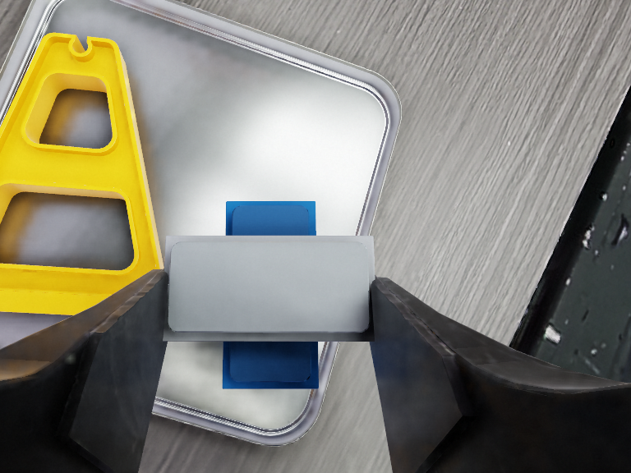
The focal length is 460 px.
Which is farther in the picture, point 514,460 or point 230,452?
point 230,452

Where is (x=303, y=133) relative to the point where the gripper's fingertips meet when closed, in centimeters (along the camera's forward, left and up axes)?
(9.0, -0.8, 6.1)

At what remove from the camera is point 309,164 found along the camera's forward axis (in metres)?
0.229

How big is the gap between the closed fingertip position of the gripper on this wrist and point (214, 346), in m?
0.086

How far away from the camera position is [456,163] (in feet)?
0.811

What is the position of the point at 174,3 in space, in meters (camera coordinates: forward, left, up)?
(0.218, 0.068, 0.113)

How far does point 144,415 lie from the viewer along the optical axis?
0.118 m

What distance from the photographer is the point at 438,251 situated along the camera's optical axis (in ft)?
0.782

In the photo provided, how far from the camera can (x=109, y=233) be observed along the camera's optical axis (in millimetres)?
205

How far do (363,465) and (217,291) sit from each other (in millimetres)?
134

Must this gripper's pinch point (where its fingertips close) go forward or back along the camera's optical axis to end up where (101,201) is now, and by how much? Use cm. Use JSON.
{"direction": "forward", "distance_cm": 6.5}

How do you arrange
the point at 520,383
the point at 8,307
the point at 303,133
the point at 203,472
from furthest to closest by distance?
the point at 303,133
the point at 203,472
the point at 8,307
the point at 520,383

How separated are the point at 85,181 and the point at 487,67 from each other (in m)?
0.215

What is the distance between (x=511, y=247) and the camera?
247mm

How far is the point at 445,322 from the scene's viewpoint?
104 mm

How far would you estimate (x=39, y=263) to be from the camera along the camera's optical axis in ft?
0.650

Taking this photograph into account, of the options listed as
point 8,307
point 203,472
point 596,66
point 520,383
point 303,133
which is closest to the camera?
point 520,383

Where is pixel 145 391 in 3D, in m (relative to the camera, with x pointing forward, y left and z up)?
(0.119, 0.045, -0.041)

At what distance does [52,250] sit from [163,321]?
101mm

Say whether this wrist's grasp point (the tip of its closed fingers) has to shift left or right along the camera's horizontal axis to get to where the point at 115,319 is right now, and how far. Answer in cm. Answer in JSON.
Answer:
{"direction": "left", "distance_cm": 2.9}

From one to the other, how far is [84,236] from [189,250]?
9.7 centimetres

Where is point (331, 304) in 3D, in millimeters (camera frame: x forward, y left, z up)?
(134, -4, -20)

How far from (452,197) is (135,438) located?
189 mm

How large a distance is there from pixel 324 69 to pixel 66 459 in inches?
8.21

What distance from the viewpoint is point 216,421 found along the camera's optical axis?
0.205 meters

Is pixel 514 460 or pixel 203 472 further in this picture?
pixel 203 472

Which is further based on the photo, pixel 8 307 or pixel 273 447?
pixel 273 447
